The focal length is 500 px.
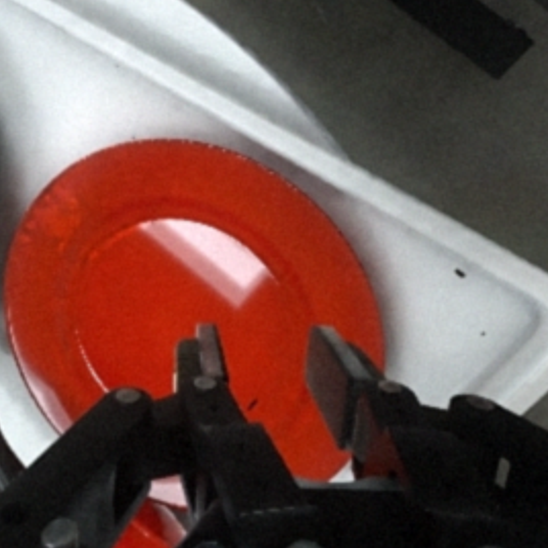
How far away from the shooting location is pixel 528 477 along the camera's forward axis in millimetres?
118

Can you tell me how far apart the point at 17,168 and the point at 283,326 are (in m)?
0.214

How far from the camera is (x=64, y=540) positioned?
0.075 metres

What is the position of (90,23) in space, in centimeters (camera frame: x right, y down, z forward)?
(-10.5, -14.3, 26.3)

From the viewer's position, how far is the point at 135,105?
0.298 meters

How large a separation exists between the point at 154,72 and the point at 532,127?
82.7 cm

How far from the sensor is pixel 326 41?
93.1 centimetres

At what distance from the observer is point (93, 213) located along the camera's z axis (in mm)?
311

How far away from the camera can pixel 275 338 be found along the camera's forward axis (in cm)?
32.7

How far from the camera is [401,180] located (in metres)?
0.989

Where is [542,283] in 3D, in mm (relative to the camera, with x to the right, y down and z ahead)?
(118, 3, 270)

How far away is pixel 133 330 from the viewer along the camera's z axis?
1.128 feet

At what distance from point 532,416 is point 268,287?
0.936 metres

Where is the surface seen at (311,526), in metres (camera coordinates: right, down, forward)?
(0.004, 0.036, 0.077)

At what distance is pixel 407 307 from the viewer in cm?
31.1
